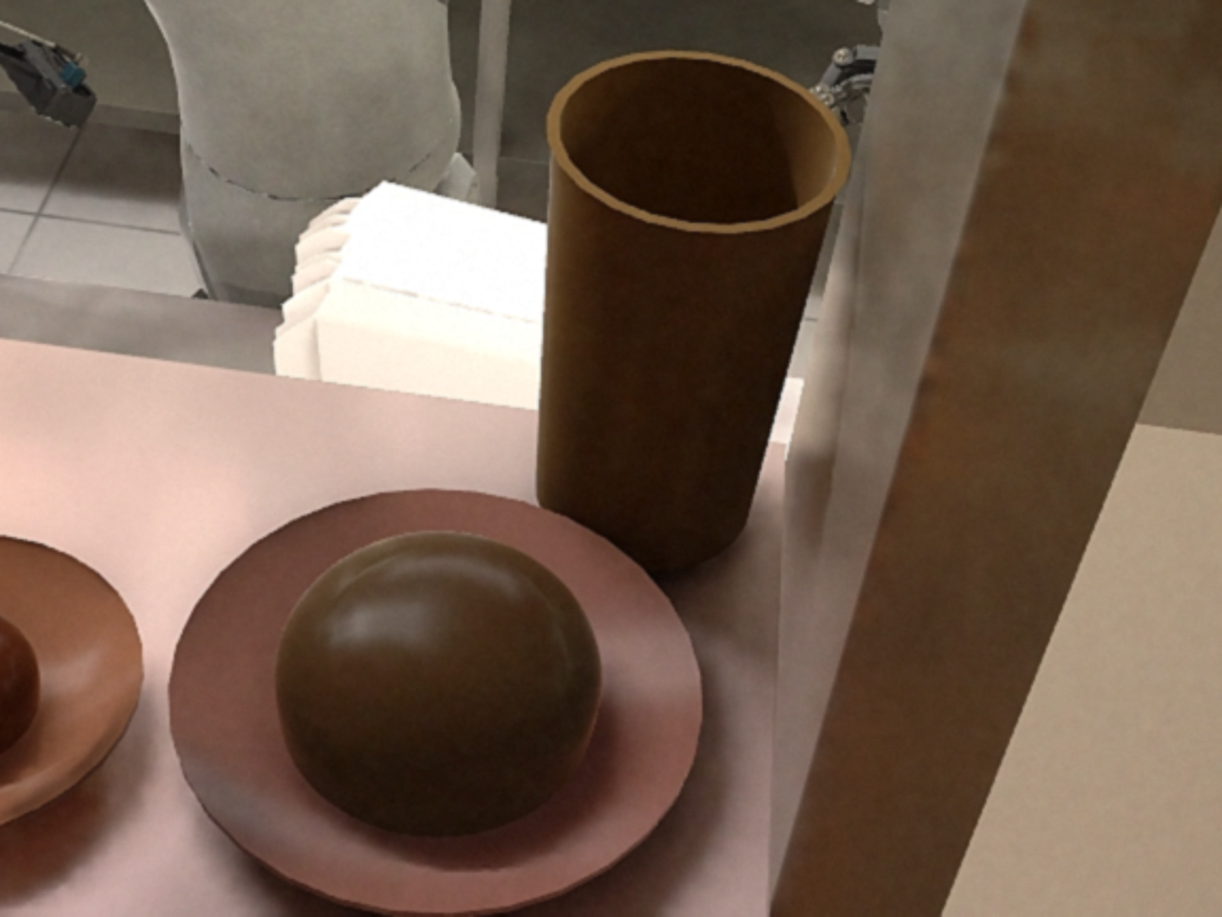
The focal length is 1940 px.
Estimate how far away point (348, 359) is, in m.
1.188
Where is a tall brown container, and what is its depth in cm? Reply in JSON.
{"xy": [669, 293], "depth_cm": 59.1}
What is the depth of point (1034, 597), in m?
0.488
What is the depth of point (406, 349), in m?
1.168
